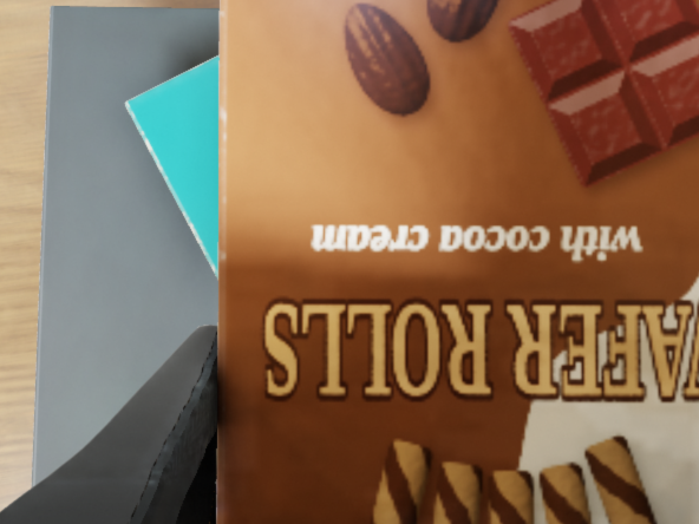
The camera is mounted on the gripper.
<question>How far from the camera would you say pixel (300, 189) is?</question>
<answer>9 cm</answer>
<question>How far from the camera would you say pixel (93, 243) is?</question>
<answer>22 cm</answer>
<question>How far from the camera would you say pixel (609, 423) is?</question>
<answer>9 cm</answer>
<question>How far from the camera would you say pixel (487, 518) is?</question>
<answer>9 cm</answer>
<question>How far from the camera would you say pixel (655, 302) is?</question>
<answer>9 cm</answer>
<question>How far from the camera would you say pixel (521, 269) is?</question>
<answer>9 cm</answer>
